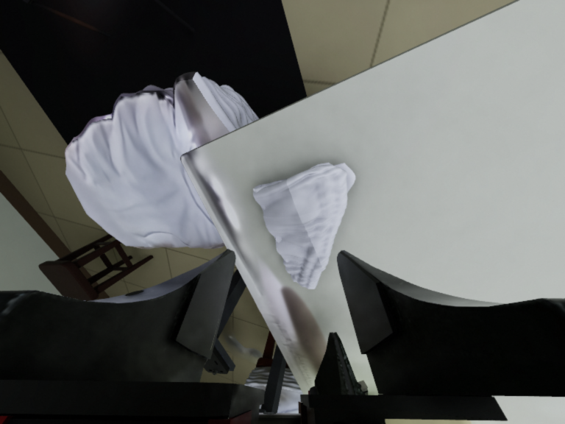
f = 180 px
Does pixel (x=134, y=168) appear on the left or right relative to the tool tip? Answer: Left.
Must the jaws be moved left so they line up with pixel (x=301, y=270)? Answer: Nope.
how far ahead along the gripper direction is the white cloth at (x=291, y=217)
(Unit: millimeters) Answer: 54 millimeters.
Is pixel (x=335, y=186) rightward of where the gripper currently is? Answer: Yep.
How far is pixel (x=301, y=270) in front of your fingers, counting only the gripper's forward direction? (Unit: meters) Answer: 0.036 meters.
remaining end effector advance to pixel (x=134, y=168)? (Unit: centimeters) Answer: 20.7 centimeters.
